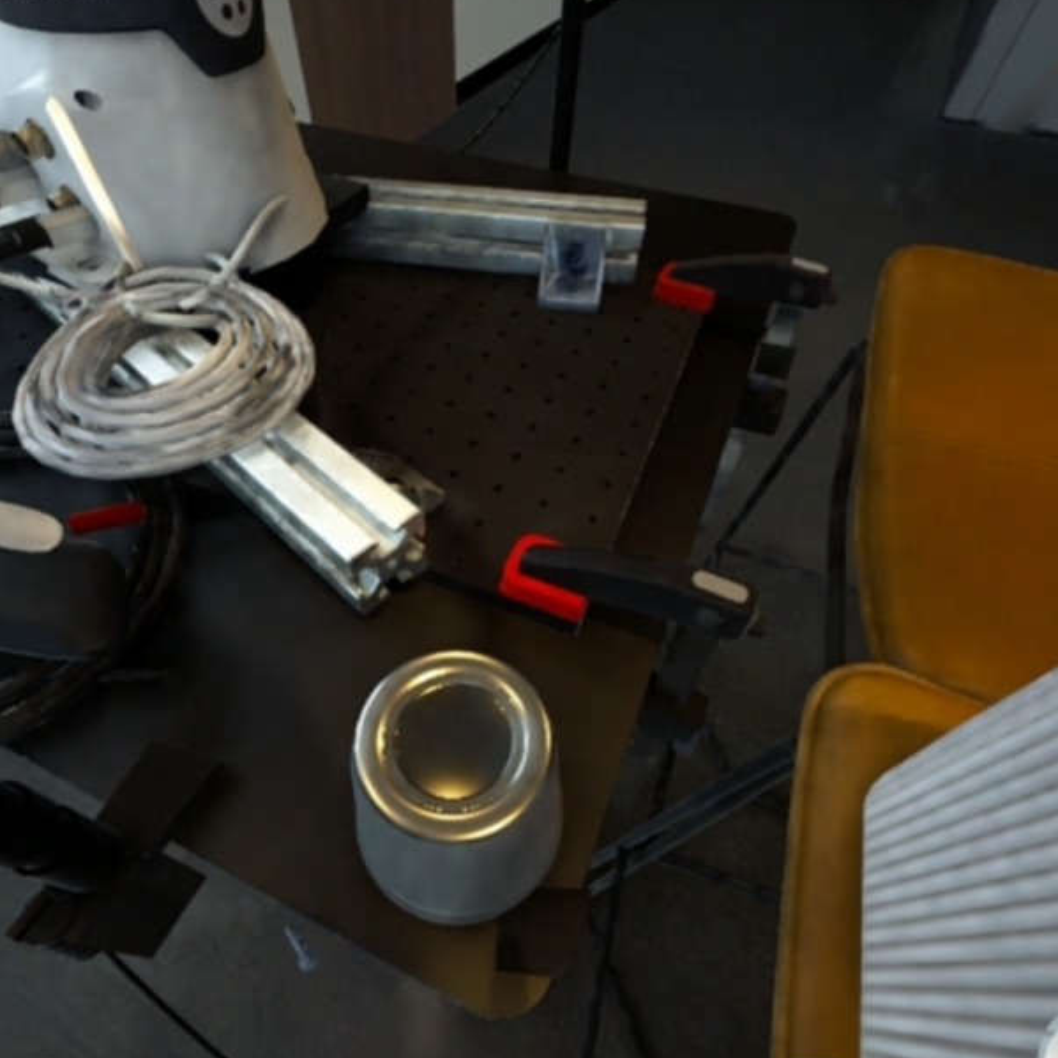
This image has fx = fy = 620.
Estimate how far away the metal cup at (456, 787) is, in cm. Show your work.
Physical size ≈ 5.7 cm
Edge pixels: (355, 795), (558, 779)
Size in pixels = √((558 - 355)² + (795 - 779)²) = 204 px
Distance from the camera = focal length × physical size / size in pixels = 620 × 5.7 / 204 = 17.3 cm
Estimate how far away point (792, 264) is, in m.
0.377
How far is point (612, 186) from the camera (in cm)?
54.6
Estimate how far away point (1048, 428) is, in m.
0.436
